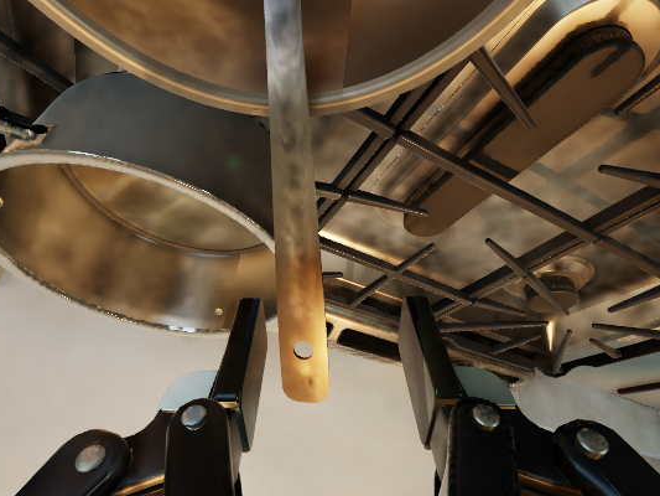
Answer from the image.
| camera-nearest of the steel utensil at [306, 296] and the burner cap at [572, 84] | steel utensil |
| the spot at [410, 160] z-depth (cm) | 37.4 |
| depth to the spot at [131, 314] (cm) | 34.9 |
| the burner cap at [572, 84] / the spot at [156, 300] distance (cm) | 38.2 |
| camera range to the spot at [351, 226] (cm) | 47.6 |
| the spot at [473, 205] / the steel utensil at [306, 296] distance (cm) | 27.6 |
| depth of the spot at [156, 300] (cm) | 36.4 |
